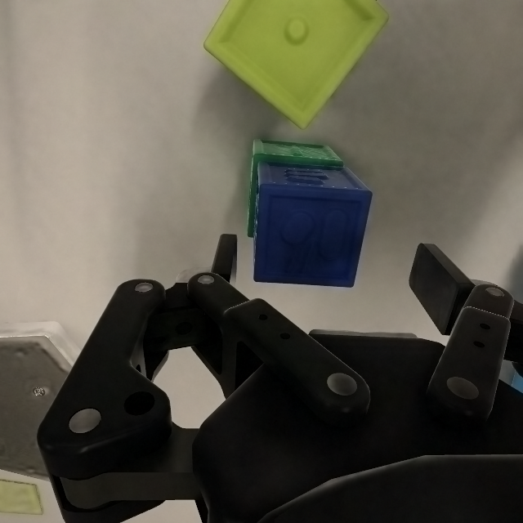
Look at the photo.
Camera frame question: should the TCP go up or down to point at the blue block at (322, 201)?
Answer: Up
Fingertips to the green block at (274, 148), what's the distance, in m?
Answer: 0.102 m
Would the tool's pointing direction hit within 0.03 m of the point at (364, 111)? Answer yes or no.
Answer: No
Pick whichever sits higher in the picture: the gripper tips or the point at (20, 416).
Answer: The gripper tips
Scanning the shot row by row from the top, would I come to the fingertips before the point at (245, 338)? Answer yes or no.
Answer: Yes
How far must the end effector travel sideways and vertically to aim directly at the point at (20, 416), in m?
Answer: Left 0.258 m, down 0.224 m
